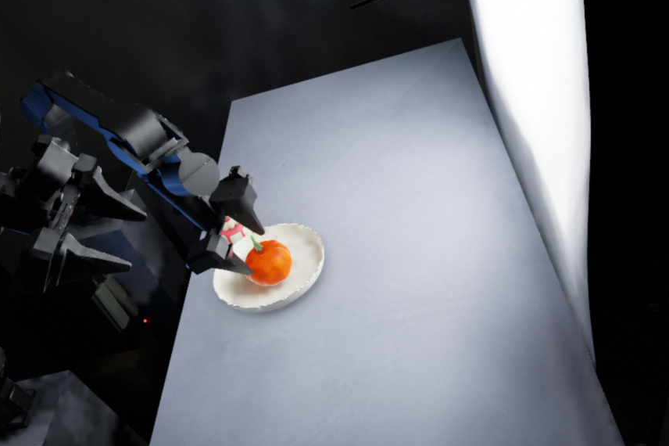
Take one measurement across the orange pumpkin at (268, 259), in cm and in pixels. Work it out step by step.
Actual size: about 7.8 cm
Opposite edges: (263, 285), (273, 240)
Apparent size = sqrt((273 - 263)^2 + (285 - 240)^2) = 46 px
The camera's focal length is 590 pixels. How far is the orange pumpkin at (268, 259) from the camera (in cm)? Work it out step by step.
Depth = focal length * actual size / apparent size = 590 * 7.8 / 46 = 100.0 cm
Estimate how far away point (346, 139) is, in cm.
125.2
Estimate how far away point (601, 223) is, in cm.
195.5
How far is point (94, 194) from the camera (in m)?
0.715
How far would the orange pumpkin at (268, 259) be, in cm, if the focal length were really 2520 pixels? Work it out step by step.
Depth = focal length * actual size / apparent size = 2520 * 7.8 / 46 = 427.3 cm
